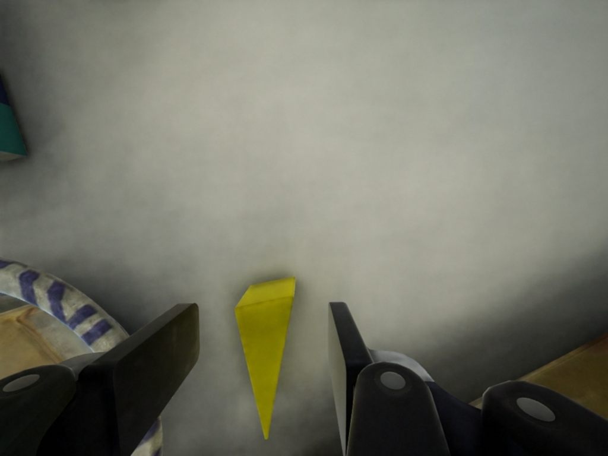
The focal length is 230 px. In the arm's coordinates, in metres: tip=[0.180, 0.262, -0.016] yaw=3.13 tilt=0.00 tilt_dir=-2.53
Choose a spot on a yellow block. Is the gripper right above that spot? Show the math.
Yellow block: at (261, 332)
Going straight down, the gripper lands at: (267, 314)
Gap right in the picture: about -0.002 m
Gap up in the picture: about -0.008 m
Picture right, in the arm's axes = (cos(yaw), sin(yaw)) = (cos(3.13), sin(3.13)) = (-1.000, 0.012)
Picture up, in the arm's axes = (-sin(yaw), cos(yaw)) = (-0.012, -1.000)
Move = gap right * picture right + gap up * picture up = -0.002 * (-1.000, 0.012) + (-0.008) * (-0.012, -1.000) = (0.002, 0.008) m
New position = tip + move = (0.180, 0.262) + (0.002, 0.008) = (0.182, 0.270) m
Distance to move = sqrt(0.002^2 + 0.008^2) = 0.008 m
Lined up (within 0.02 m)? 0.008 < 0.02, so yes
